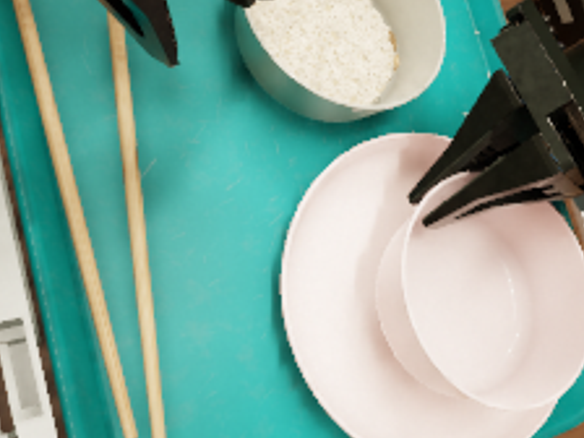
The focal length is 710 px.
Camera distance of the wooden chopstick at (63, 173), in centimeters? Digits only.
34.3
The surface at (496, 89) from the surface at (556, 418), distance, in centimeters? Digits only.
20.8
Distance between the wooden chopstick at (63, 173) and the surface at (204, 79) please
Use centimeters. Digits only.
9.0
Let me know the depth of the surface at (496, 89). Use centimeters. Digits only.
30.4
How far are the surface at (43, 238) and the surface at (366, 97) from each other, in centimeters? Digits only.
18.5
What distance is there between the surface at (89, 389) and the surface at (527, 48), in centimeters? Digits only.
24.1
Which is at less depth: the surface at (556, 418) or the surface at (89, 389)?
surface at (89, 389)
